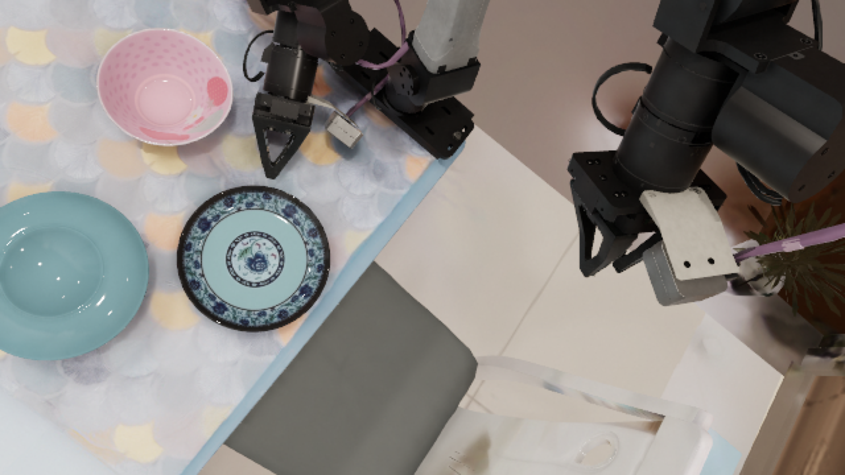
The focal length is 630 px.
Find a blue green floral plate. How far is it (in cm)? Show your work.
Pixel: (240, 231)
Edge pixels: (176, 258), (329, 258)
Size in pixels = 329 − 176 = 153 px
Real size ≈ 17.9 cm
Depth = focal length × real size ÷ size in pixels = 630 × 17.9 ÷ 153 = 73.7 cm
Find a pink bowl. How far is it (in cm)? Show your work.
Pixel: (193, 100)
Edge pixels: (117, 41), (209, 133)
Size in pixels = √((209 − 117)² + (133 − 41)²) = 130 px
Real size ≈ 14.9 cm
Depth = focal length × real size ÷ size in pixels = 630 × 14.9 ÷ 130 = 72.2 cm
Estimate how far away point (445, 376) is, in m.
1.14
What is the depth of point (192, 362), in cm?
73.4
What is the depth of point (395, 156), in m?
0.86
